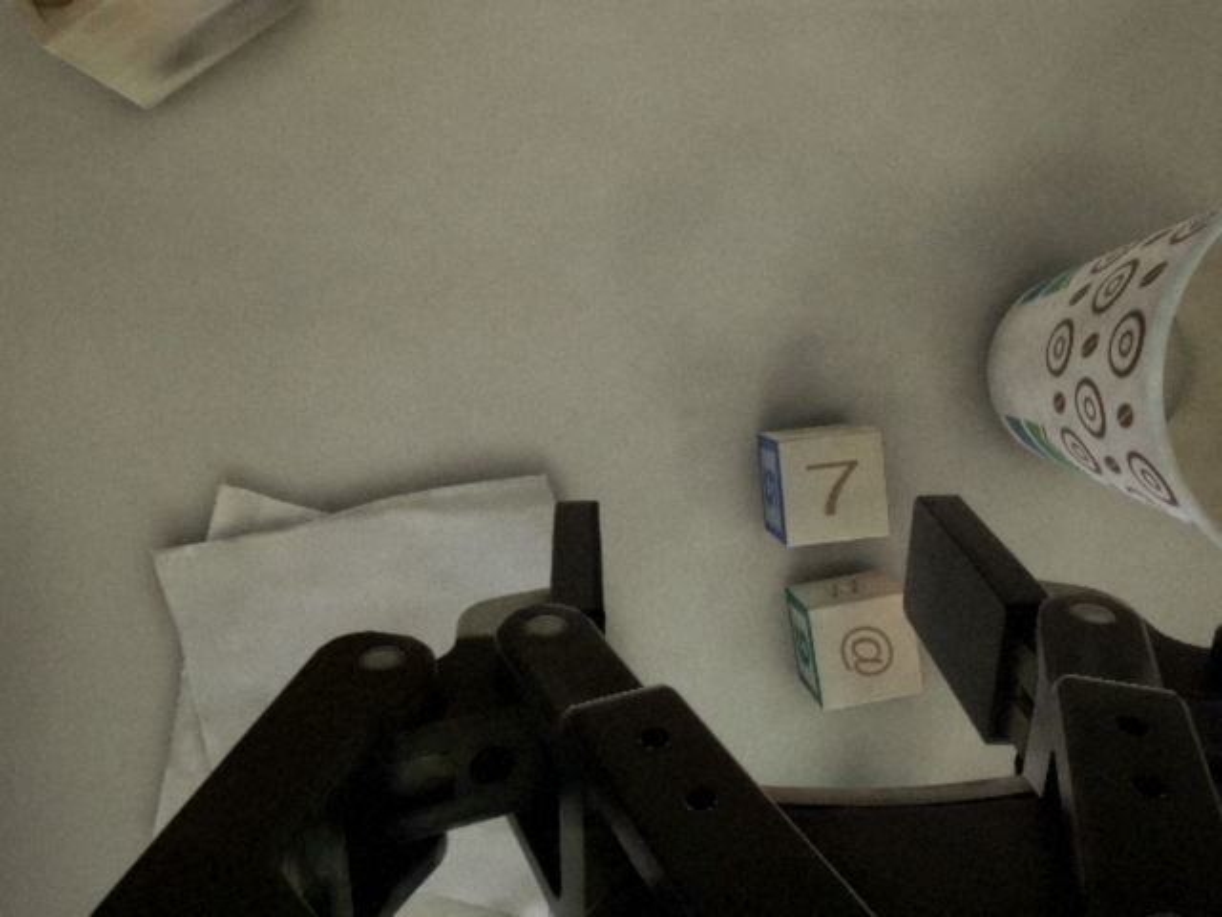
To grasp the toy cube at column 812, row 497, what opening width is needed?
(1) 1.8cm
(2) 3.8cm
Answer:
(2) 3.8cm
